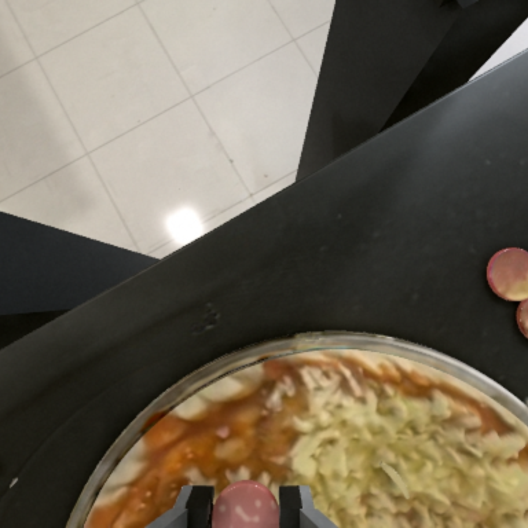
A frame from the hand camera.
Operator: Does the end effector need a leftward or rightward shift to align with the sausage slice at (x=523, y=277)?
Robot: Right, as far as I can tell.
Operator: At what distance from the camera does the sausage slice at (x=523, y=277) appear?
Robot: The sausage slice at (x=523, y=277) sits about 18.5 cm away.
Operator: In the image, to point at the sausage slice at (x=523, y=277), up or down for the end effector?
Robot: Camera frame says up.
